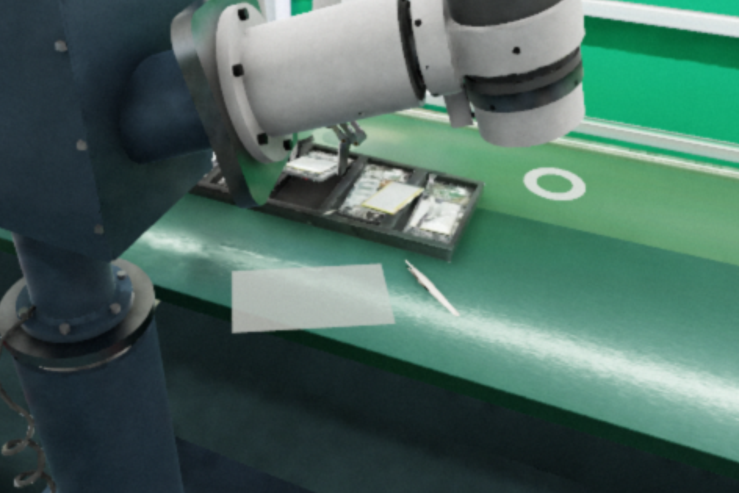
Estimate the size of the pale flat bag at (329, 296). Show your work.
True span ≈ 20.6 cm
Endpoints: (231, 302), (387, 293)
Span in pixels = √((387 − 231)² + (302 − 293)²) = 156 px
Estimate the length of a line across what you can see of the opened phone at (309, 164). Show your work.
True span ≈ 7.2 cm
Endpoints: (291, 160), (336, 170)
Span in pixels = √((336 − 291)² + (170 − 160)²) = 46 px
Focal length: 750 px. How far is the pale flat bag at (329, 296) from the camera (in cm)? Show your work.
Depth = focal length × true span / span in pixels = 750 × 20.6 / 156 = 99.0 cm
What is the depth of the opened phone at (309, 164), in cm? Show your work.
Depth = focal length × true span / span in pixels = 750 × 7.2 / 46 = 117.4 cm
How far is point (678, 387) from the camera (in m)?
0.861
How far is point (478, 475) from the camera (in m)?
1.619
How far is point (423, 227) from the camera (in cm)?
108.0
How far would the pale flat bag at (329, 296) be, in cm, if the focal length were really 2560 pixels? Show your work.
Depth = focal length × true span / span in pixels = 2560 × 20.6 / 156 = 338.1 cm
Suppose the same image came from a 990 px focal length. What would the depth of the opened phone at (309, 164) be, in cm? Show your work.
Depth = focal length × true span / span in pixels = 990 × 7.2 / 46 = 155.0 cm
